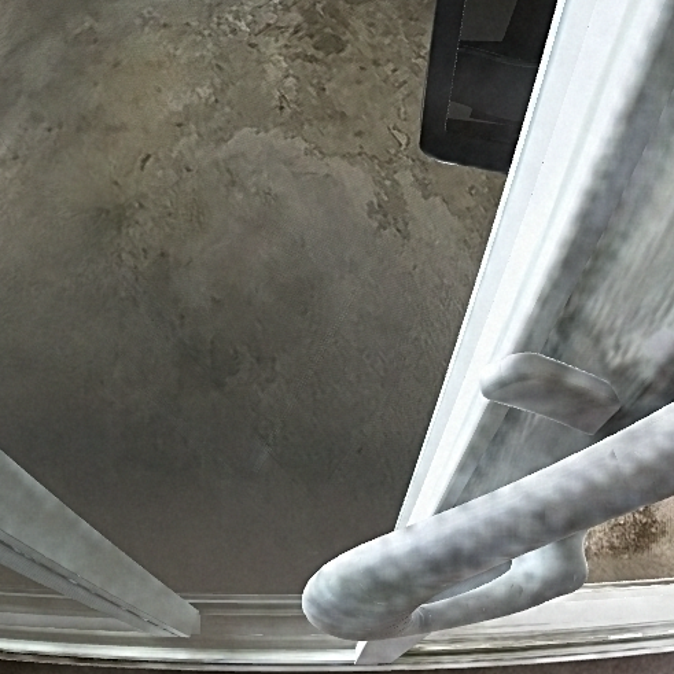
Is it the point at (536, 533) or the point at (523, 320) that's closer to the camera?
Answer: the point at (536, 533)
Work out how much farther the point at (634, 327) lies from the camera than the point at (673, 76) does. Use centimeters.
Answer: roughly 3.4 centimetres
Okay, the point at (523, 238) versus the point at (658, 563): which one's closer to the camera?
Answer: the point at (523, 238)
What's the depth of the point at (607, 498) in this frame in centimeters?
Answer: roughly 7.2 centimetres
